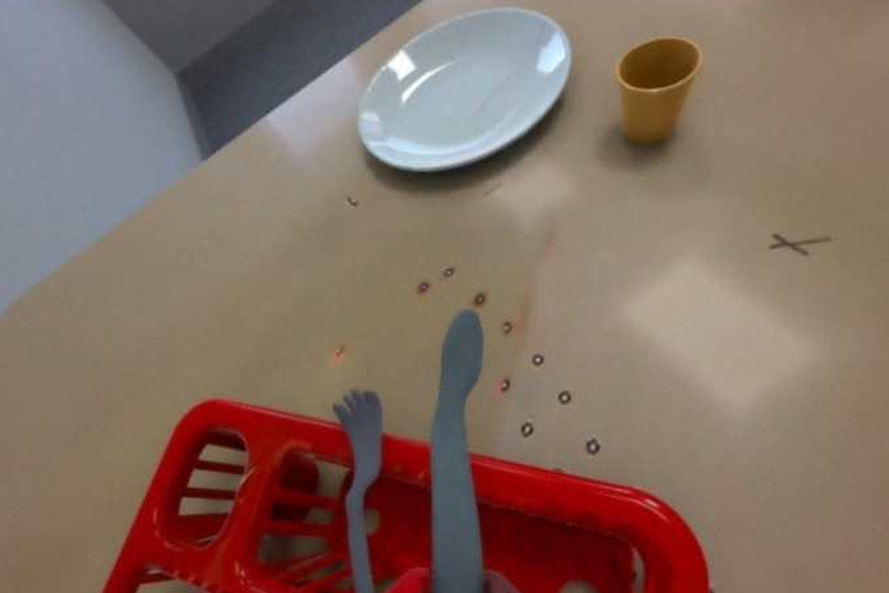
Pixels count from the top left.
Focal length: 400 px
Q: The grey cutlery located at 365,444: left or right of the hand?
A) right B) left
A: B) left
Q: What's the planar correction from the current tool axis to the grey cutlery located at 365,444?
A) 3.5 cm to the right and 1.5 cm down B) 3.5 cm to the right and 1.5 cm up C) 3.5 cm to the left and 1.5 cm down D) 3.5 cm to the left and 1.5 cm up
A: D) 3.5 cm to the left and 1.5 cm up
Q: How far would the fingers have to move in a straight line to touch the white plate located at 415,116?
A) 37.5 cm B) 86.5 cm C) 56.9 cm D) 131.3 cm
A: A) 37.5 cm
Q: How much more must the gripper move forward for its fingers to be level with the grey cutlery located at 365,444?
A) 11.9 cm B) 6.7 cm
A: B) 6.7 cm
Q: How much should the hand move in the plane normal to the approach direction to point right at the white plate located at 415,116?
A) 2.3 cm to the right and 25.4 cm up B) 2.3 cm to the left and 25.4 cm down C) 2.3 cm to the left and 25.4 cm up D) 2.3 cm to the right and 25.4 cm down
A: C) 2.3 cm to the left and 25.4 cm up
